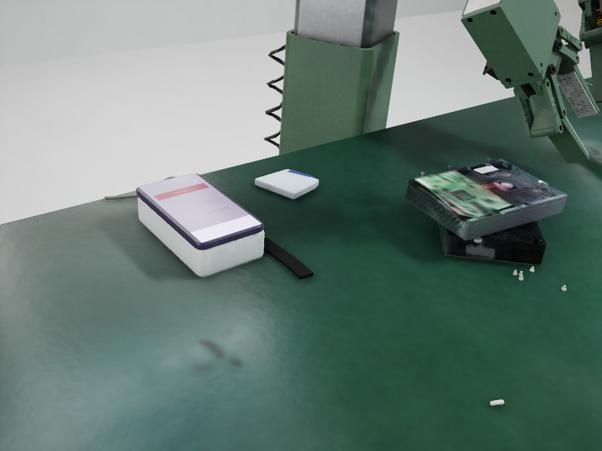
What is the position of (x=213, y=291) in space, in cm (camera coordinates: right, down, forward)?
(-8.1, 6.1, 61.5)

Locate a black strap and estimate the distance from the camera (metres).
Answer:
(288, 262), 0.659 metres

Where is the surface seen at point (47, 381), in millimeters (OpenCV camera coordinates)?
(-191, 118, 502)

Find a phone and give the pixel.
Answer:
(219, 218)

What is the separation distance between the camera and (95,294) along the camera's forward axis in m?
0.598

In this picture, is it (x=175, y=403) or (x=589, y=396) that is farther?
(x=589, y=396)

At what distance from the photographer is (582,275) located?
2.252 ft

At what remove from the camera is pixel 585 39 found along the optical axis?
80.7 cm

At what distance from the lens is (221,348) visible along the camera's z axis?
54.8 cm

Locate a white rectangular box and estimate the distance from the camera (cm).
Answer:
(222, 257), 63.3 cm

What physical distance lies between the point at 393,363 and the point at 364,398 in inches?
1.95

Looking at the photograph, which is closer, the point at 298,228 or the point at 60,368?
the point at 60,368

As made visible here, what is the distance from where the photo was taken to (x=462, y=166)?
2.958 feet

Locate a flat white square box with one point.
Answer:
[299, 187]

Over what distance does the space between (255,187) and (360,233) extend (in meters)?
0.153

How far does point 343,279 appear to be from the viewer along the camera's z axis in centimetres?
64.9

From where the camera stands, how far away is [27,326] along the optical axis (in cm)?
55.4

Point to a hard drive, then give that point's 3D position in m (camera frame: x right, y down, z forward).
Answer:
(467,204), at (0.173, -0.022, 0.695)

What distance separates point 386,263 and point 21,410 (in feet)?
1.188

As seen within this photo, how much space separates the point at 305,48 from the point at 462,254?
47.3 cm

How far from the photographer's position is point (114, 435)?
0.463 m
